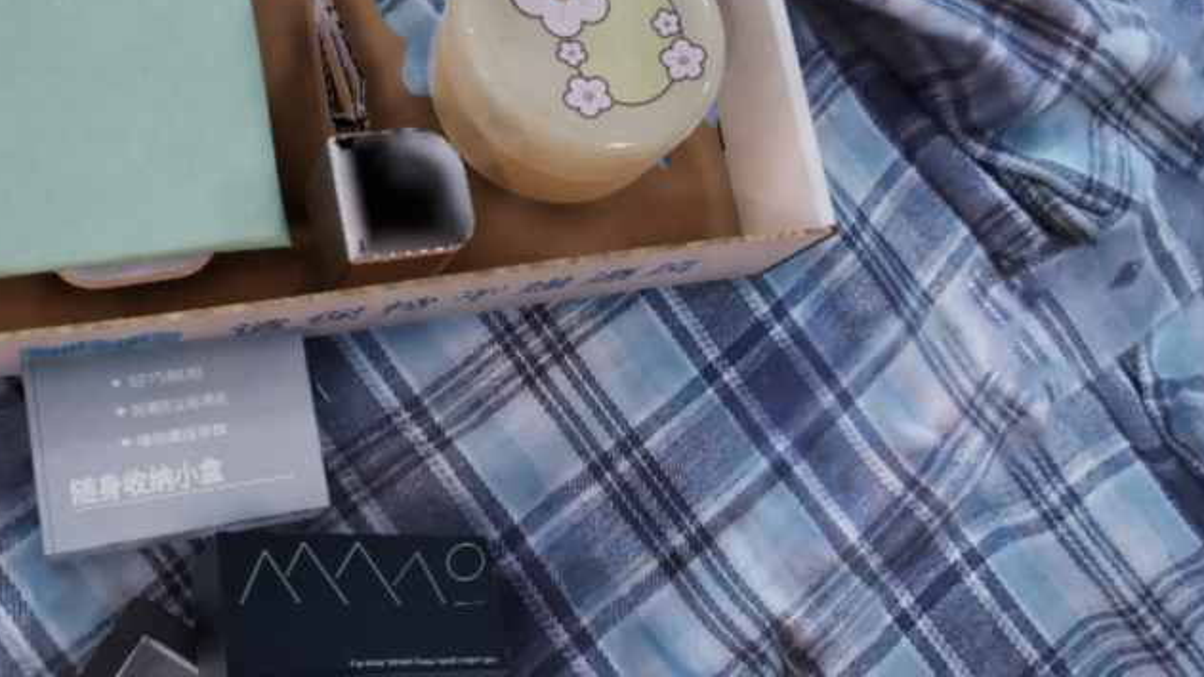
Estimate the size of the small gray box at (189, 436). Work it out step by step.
True size ≈ 6.5 cm
Opposite edges: (32, 463), (314, 416)
Apparent size = √((314 - 32)² + (463 - 416)²) = 286 px
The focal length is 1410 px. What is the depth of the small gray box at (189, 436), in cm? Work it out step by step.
Distance from the camera = focal length × true size / apparent size = 1410 × 6.5 / 286 = 32.0 cm
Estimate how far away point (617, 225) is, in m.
0.398
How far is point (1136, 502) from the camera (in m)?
0.429
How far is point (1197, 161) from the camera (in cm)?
47.5
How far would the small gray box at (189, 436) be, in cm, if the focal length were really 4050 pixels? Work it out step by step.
Distance from the camera = focal length × true size / apparent size = 4050 × 6.5 / 286 = 92.0 cm
